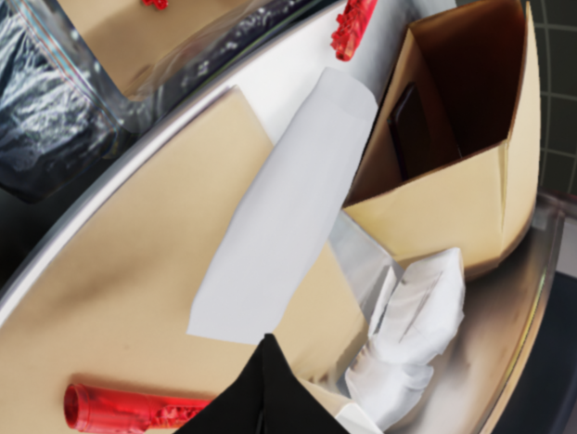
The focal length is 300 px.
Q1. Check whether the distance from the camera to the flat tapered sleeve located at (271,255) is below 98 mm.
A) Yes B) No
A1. B) No

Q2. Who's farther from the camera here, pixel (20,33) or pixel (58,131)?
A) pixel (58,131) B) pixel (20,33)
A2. A) pixel (58,131)

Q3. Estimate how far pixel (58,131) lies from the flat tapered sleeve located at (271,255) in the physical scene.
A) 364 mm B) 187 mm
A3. B) 187 mm

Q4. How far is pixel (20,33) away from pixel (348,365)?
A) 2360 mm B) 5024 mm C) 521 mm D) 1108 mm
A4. C) 521 mm

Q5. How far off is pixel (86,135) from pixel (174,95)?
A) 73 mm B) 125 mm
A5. A) 73 mm

